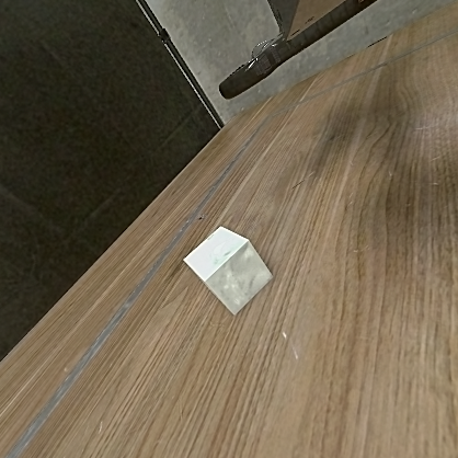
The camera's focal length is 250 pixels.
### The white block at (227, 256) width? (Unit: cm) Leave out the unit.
7.3

